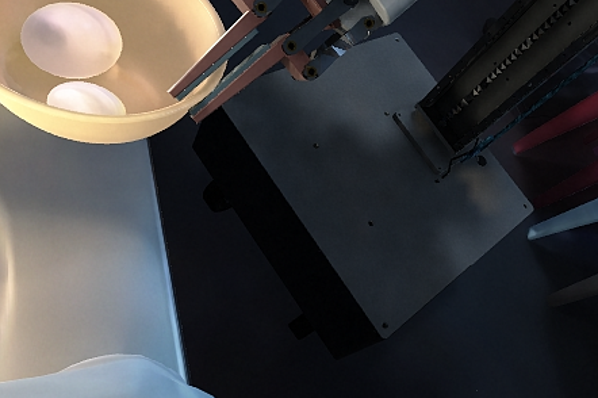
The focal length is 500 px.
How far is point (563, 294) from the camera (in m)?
1.618
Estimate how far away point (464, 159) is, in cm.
107.4
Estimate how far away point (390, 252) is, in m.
0.964
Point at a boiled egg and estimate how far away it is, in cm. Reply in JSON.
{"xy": [61, 31], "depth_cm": 29.4}
